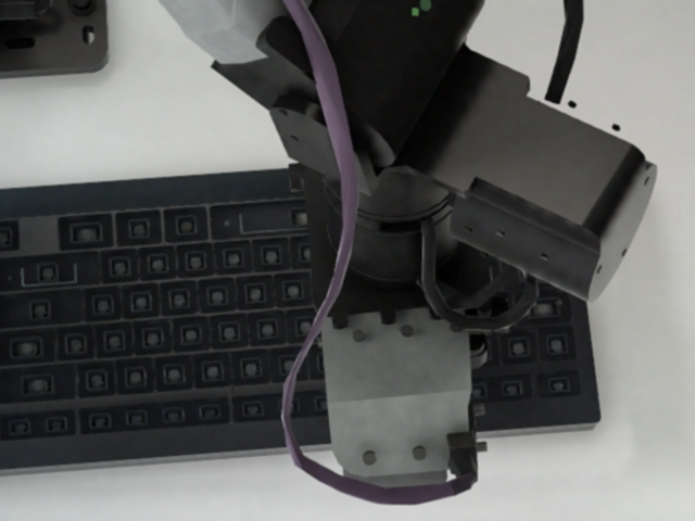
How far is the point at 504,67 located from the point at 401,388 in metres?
0.14

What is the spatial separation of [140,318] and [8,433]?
0.09 m

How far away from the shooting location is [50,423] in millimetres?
904

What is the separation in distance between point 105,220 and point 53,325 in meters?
0.06

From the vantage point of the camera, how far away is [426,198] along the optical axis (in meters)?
0.70

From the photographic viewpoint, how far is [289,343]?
0.91 m

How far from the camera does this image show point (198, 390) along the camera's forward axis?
0.91 meters

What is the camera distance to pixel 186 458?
35.61 inches

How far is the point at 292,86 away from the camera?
0.61 metres

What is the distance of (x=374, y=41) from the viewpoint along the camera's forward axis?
608 mm

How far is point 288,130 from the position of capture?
2.102ft

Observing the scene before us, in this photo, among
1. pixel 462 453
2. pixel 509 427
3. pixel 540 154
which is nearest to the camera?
pixel 540 154

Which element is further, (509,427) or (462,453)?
(509,427)

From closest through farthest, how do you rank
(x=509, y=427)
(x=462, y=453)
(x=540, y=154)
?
(x=540, y=154) → (x=462, y=453) → (x=509, y=427)

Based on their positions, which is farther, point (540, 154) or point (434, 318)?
point (434, 318)

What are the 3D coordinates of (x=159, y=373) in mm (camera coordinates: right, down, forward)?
(-93, 56, 913)

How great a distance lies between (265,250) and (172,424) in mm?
101

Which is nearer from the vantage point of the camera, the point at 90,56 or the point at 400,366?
the point at 400,366

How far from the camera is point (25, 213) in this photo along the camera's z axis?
932mm

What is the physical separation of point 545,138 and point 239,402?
30.7cm

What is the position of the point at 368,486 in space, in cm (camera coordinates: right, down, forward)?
(0.8, 8.4, 68.1)

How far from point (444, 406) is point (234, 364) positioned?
0.21 meters

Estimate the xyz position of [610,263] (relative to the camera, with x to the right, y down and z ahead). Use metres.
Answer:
(0.098, 0.001, 0.686)
